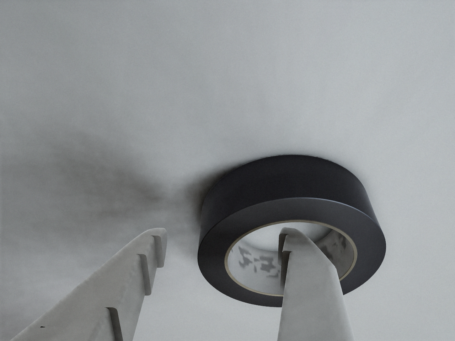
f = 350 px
The distance from the fingertips to point (50, 252) is 7.5cm.
Lining my fingers up with point (100, 185) takes a sideways move of 3.9cm to the left.
Measured sideways from the fingers, the position of point (43, 224) is 6.5cm to the left.
Per the wrist feed, pointing the jaws at point (100, 185) needs a move up.
The approach-axis offset between the TCP and point (43, 224) is 1.6cm.
The axial distance from the jaws to point (100, 185) is 1.0cm.
